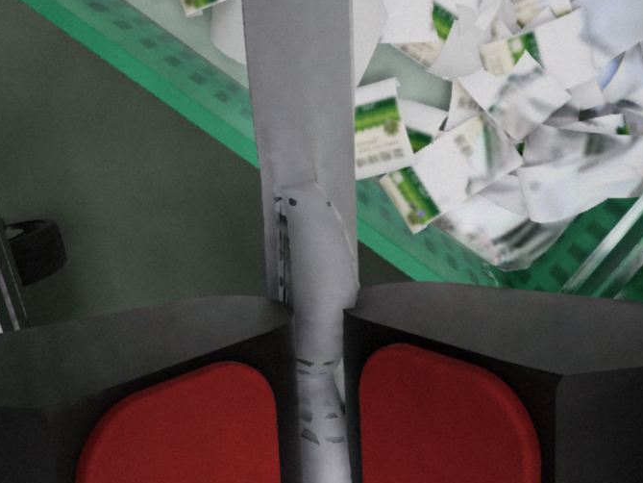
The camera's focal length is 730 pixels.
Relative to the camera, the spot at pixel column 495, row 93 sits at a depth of fifty-five centimetres.
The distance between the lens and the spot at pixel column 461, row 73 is fifty-six centimetres.
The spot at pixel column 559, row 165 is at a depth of fifty-six centimetres.
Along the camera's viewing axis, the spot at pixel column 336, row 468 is twelve centimetres out.
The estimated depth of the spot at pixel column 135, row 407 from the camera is nine centimetres.
